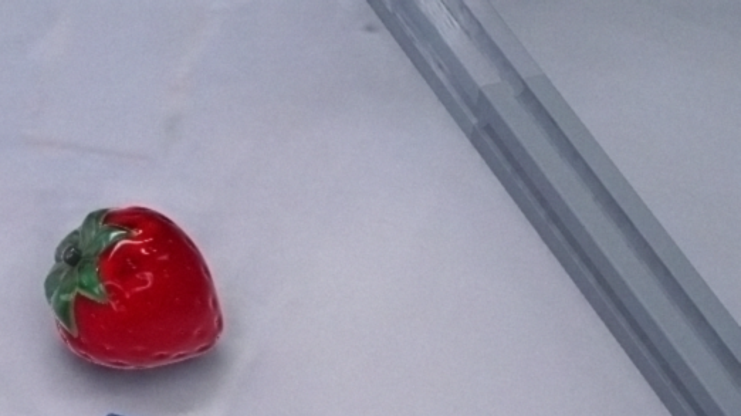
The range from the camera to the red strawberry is 41.7 inches.
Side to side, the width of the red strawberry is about 1.6 inches.
